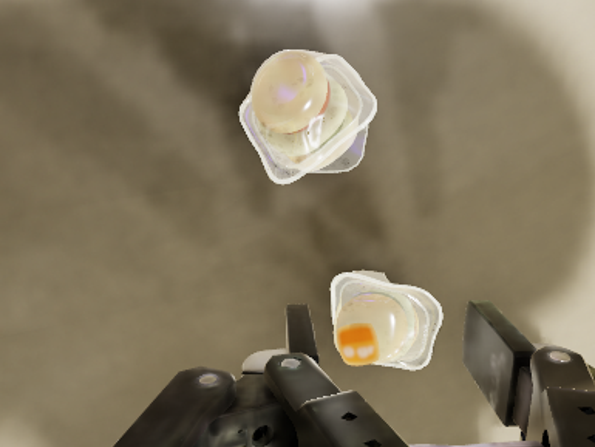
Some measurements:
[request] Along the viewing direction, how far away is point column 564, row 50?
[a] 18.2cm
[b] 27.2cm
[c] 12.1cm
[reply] a
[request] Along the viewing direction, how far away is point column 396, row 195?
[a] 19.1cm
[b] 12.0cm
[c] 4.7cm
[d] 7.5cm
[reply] a
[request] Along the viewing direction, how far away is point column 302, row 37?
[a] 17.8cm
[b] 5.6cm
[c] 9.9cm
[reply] a
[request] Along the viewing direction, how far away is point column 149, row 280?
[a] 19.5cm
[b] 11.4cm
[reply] a
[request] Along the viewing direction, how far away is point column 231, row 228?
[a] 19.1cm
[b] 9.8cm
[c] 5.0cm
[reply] a
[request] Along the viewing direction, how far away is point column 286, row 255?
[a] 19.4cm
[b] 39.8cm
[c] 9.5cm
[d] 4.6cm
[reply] a
